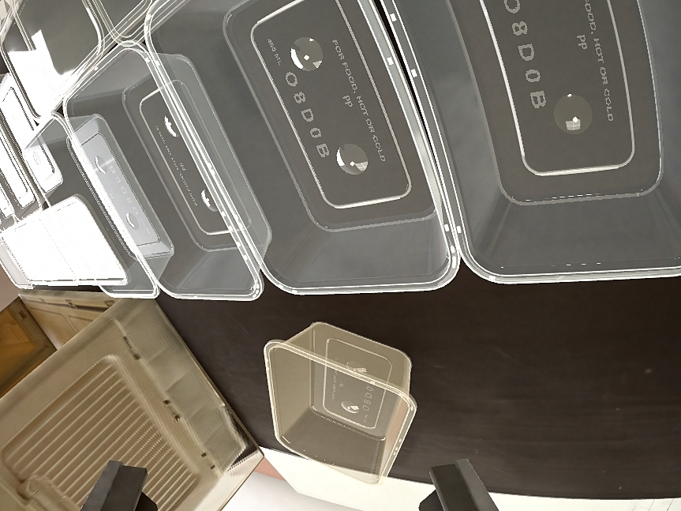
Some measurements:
how far is the hand from the spot at <219, 362> at the finger tips
The spot at <219, 362> sits 32.7 centimeters from the gripper's fingertips.
Fingertips: closer than 20 centimeters to the spot at <167, 374>? Yes or no?
No.
How far does the spot at <516, 425> sit to either side of the jaws?
The left/right gap between the gripper fingers and the spot at <516, 425> measures 17.5 centimeters right.
